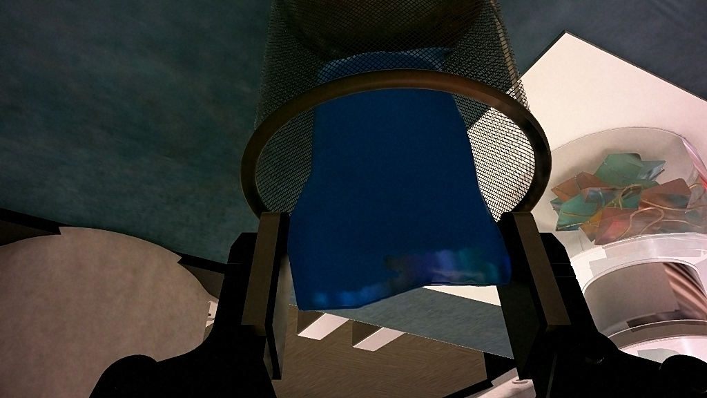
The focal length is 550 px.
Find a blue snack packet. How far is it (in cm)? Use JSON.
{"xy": [349, 236], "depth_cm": 13.7}
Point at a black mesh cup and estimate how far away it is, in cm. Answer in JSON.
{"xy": [390, 18], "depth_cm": 22.7}
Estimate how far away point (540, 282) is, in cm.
12.5
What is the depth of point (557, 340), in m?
0.118
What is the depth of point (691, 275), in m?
0.258
